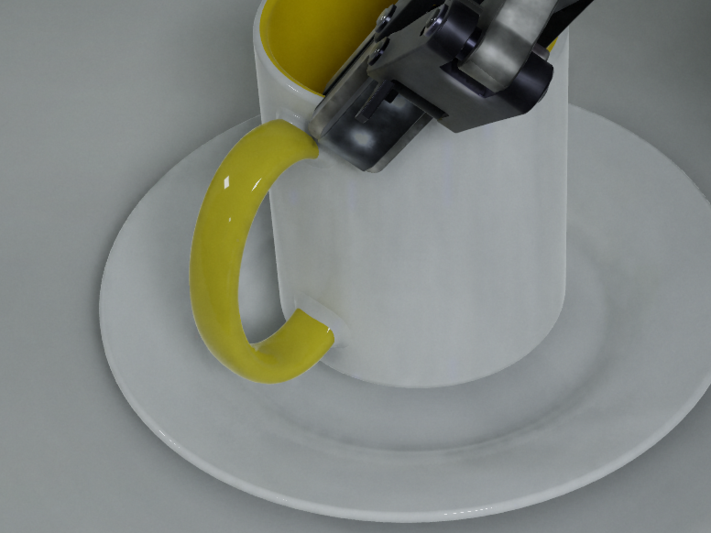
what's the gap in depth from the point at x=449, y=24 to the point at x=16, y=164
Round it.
29 cm
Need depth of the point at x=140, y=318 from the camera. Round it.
64 cm
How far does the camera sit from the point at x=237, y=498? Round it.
61 cm
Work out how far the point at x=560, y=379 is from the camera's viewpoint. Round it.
63 cm
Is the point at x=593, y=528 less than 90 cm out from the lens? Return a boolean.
True
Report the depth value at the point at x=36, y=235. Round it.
69 cm
